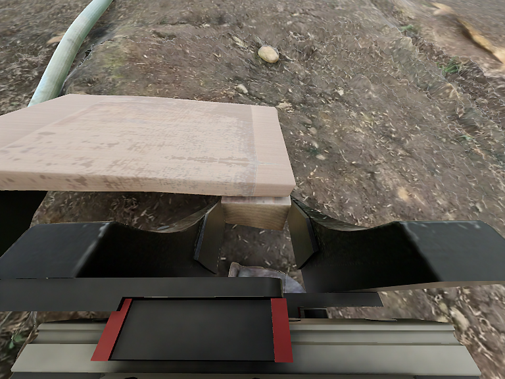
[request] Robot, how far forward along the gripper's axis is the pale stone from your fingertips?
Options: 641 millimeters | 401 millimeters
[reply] 401 millimeters
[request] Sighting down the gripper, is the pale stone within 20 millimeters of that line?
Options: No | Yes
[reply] No
